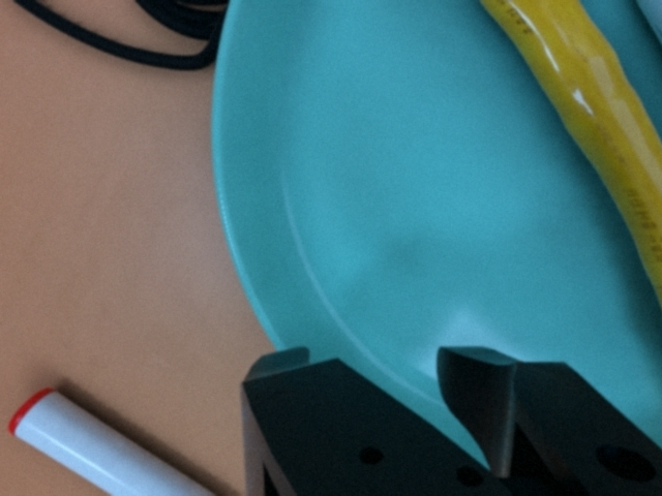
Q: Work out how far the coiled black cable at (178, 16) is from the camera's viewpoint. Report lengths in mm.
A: 134 millimetres
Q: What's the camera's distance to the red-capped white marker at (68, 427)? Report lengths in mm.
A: 155 millimetres
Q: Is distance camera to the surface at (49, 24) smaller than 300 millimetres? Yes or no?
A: Yes
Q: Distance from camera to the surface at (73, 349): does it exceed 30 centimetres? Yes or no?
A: No
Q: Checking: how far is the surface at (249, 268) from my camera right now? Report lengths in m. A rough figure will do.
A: 0.10 metres
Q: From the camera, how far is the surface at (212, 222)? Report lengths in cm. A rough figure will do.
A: 15 centimetres
